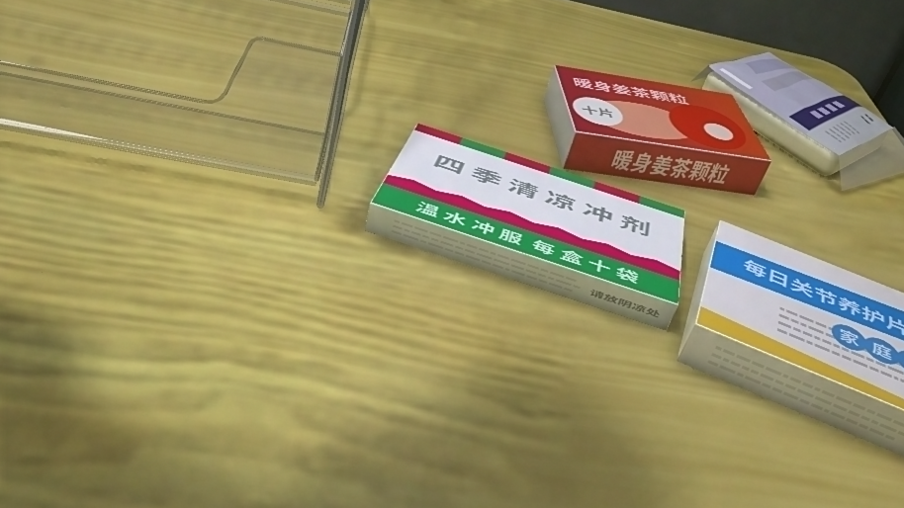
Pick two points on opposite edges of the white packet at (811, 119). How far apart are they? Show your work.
Real span ≈ 11.8 cm
Edge pixels: (725, 61), (893, 175)
Span in the image = √((893 - 725)² + (175 - 61)²) = 203 px
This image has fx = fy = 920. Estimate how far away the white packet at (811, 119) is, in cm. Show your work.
Depth = focal length · real span / span in the image = 920 · 11.8 / 203 = 53.5 cm
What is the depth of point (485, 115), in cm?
48.5
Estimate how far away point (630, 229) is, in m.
0.407
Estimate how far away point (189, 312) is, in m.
0.326
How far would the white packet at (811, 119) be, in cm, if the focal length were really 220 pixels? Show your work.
Depth = focal length · real span / span in the image = 220 · 11.8 / 203 = 12.8 cm
